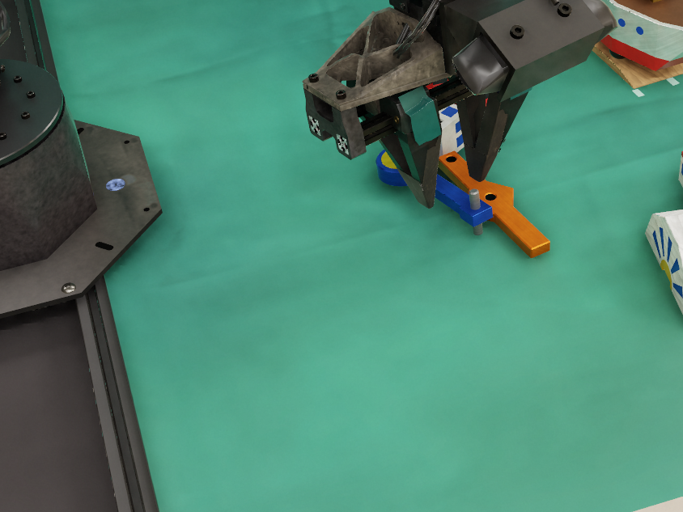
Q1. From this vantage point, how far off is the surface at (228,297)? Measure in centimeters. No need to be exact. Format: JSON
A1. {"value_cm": 75}

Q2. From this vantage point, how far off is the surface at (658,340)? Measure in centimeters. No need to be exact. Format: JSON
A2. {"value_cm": 69}

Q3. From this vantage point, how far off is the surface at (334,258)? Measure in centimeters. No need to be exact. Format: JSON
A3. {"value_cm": 76}

